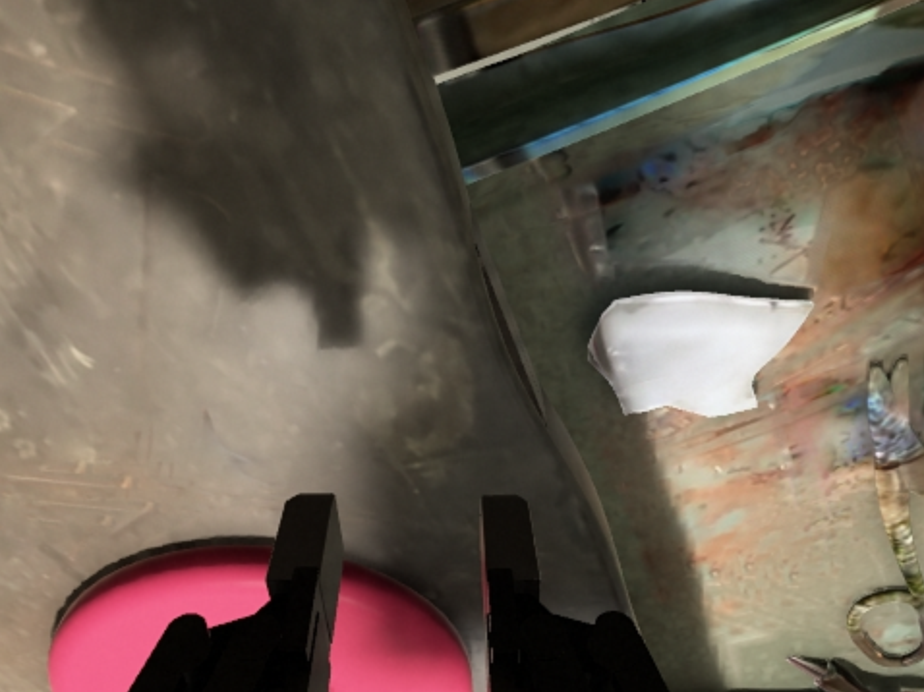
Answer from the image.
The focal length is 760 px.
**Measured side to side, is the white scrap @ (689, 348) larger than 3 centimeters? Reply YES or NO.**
YES

